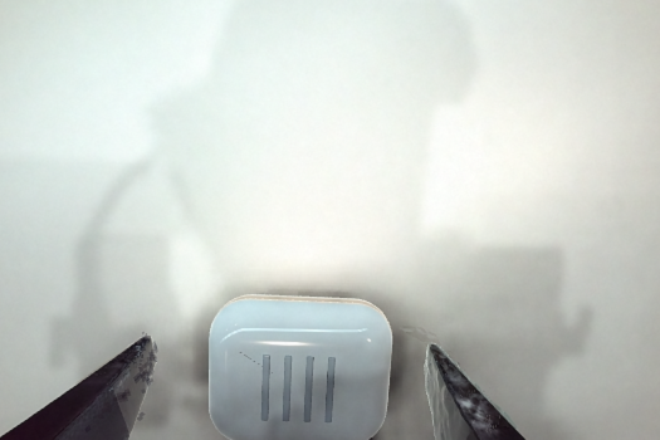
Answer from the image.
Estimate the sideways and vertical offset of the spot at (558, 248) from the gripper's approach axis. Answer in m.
Right: 0.090m, up: 0.025m.
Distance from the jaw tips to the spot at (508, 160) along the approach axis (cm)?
3.1cm.
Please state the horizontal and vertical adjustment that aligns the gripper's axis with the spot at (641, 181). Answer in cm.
Right: 11.6cm, up: 4.6cm.
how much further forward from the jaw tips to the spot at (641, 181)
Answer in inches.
1.2in.
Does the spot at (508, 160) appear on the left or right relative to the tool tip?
Right.
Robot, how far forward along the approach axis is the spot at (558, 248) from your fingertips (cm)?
2.2cm.
